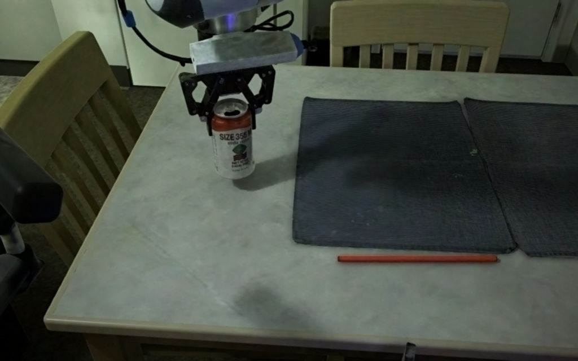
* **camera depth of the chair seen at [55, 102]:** 90.6 cm.
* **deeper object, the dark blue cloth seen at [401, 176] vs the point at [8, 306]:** The point at [8, 306].
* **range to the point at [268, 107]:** 108.3 cm.
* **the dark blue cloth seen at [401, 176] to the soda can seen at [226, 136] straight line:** 31.6 cm.
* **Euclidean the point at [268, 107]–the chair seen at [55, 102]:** 40.7 cm.
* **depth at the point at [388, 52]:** 127.3 cm.
